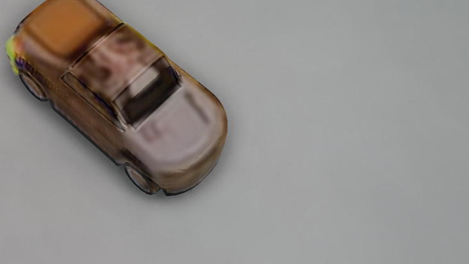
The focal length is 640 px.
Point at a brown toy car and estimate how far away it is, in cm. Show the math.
Position in the image: (166, 143)
Opposite edges: (30, 12), (210, 171)
Apparent size = sqrt((210 - 30)**2 + (171 - 12)**2) = 240 px
Physical size ~ 6.4 cm
Depth = focal length * physical size / apparent size = 640 * 6.4 / 240 = 17.1 cm
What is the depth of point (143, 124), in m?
0.16
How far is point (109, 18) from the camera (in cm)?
17.2
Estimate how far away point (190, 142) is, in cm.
15.8
